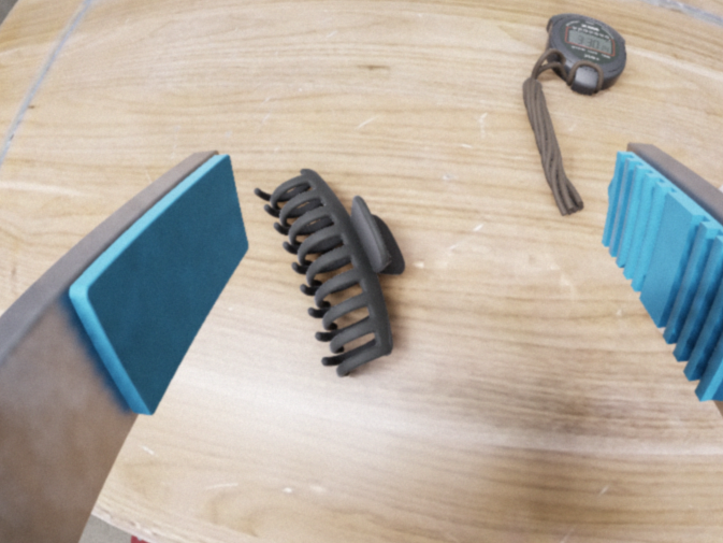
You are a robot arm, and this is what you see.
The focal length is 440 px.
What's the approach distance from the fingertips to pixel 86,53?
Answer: 284mm
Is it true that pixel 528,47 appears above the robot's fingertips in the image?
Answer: yes
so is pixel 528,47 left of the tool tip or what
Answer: no
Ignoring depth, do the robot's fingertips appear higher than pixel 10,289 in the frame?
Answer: yes
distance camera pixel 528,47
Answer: 278mm
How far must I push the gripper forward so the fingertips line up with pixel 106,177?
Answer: 176mm
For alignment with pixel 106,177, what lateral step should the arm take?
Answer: 229mm to the left
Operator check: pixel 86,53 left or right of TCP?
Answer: left
